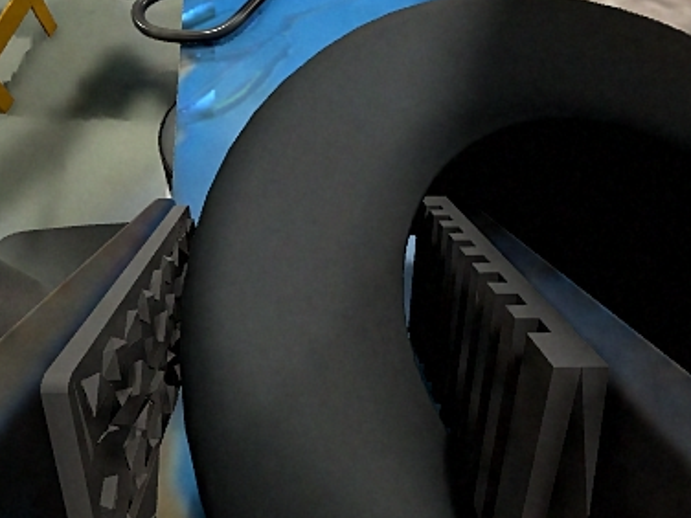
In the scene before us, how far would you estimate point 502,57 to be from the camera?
7.4cm

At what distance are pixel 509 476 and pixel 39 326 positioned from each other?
0.042 m

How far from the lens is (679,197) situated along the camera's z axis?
84mm

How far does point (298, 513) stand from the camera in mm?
51

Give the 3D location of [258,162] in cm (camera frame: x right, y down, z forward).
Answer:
(-1.2, -1.4, 5.9)

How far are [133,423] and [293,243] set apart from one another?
0.026 meters

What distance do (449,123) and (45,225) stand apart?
102.9 cm

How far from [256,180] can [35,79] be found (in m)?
1.269

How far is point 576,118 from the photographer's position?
0.075m

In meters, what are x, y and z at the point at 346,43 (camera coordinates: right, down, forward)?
(0.000, -0.035, 0.068)

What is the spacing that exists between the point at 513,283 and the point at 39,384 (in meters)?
0.041

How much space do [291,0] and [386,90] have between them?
0.639ft

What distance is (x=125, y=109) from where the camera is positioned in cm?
98.1

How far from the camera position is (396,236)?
63mm

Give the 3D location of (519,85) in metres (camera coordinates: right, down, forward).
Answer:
(0.028, -0.029, 0.074)

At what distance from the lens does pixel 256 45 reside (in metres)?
0.209

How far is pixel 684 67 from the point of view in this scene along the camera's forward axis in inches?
3.16

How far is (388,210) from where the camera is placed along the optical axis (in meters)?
0.063
